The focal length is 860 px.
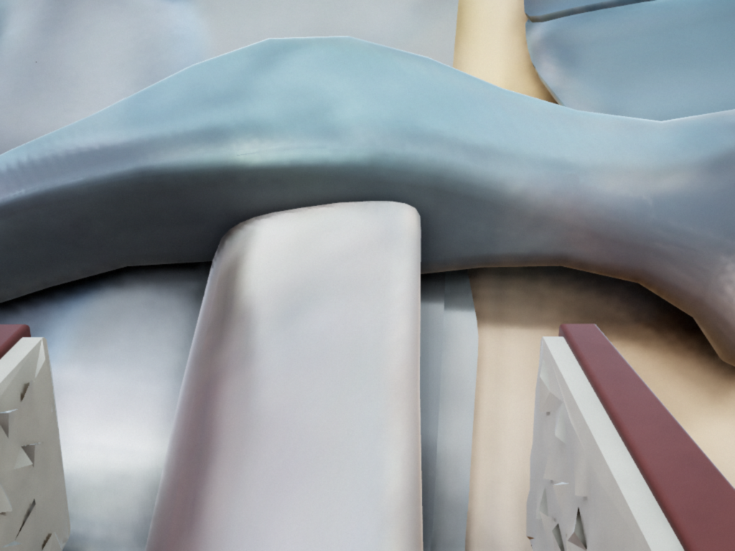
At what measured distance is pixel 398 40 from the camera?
144mm

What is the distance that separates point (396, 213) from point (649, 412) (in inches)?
1.61

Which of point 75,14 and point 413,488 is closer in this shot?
point 413,488

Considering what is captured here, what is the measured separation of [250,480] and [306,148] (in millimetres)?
37

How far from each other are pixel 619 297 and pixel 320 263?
47 mm

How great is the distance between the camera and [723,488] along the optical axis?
55 millimetres

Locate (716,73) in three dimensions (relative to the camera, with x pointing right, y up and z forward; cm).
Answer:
(5.0, 2.9, 12.5)

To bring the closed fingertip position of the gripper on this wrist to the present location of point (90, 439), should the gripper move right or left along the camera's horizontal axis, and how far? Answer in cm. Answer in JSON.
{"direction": "left", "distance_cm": 2.5}

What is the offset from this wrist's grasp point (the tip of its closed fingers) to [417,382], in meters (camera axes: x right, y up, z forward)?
(0.012, 0.005, 0.000)

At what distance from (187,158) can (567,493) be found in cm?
5.3

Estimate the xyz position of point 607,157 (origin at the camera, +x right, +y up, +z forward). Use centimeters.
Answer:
(2.8, 1.4, 10.0)

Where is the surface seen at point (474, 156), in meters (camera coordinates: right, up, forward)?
(0.012, 0.013, 0.096)

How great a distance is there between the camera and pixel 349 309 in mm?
88

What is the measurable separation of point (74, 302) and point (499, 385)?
0.056 m

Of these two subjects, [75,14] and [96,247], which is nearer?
[96,247]

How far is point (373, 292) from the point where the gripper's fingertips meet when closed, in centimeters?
1.7

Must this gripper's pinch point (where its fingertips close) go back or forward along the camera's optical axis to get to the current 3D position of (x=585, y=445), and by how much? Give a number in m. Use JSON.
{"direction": "back", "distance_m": 0.021}

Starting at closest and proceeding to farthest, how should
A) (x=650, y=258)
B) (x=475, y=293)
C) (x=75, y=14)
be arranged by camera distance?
(x=650, y=258) < (x=475, y=293) < (x=75, y=14)

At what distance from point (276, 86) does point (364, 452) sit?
4.4cm

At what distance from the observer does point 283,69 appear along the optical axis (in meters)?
0.101

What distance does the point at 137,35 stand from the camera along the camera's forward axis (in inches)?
5.68

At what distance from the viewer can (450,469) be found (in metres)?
0.100

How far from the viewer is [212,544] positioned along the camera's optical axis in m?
0.073

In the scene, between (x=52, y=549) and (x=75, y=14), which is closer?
(x=52, y=549)

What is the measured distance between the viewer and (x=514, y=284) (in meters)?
0.120

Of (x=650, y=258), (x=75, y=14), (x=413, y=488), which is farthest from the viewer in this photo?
(x=75, y=14)

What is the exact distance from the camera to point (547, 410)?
0.251 feet
